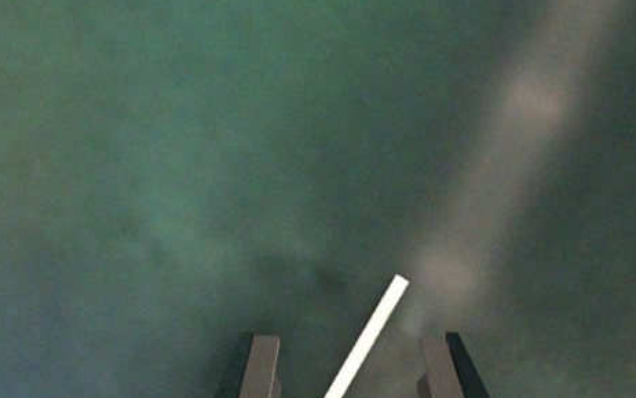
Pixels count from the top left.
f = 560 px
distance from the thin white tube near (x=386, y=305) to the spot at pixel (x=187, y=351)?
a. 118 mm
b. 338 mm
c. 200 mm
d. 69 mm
d
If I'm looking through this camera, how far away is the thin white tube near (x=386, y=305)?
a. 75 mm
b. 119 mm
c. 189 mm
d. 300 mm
c
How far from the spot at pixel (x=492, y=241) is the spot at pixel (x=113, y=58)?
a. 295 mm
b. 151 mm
b
